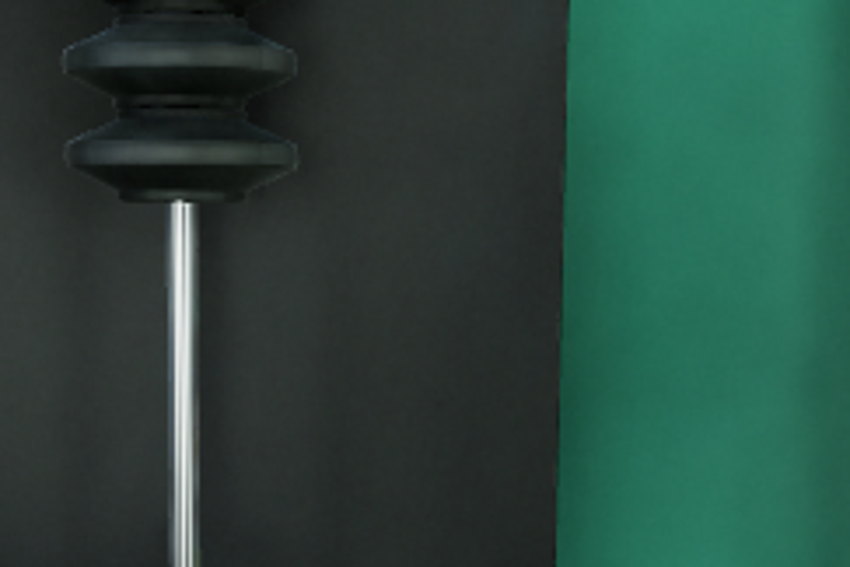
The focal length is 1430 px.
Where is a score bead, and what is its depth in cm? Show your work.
Position in the image: (183, 50)
Edge pixels: (62, 59), (297, 59)
Size in pixels = 297 - 62 = 235 px
Actual size ≈ 3.0 cm
Distance from the camera = focal length · actual size / size in pixels = 1430 · 3.0 / 235 = 18.3 cm
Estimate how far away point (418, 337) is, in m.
0.217
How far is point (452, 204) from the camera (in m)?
0.214
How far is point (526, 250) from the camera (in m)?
0.215
